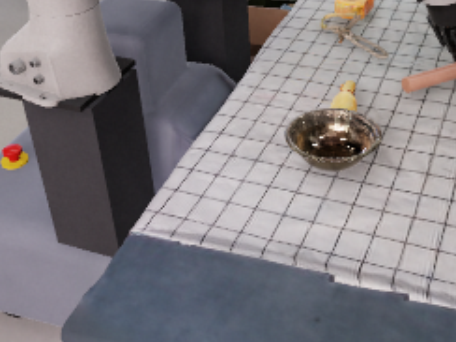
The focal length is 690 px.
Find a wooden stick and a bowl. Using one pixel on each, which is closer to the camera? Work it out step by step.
Wooden stick: pixel (427, 75), depth ≈ 111.1 cm
Bowl: pixel (342, 141), depth ≈ 99.6 cm
Comparison: 99.6 < 111.1
Answer: bowl
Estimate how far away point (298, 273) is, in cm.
78.0
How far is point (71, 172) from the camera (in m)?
1.208
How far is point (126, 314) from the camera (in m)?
0.740
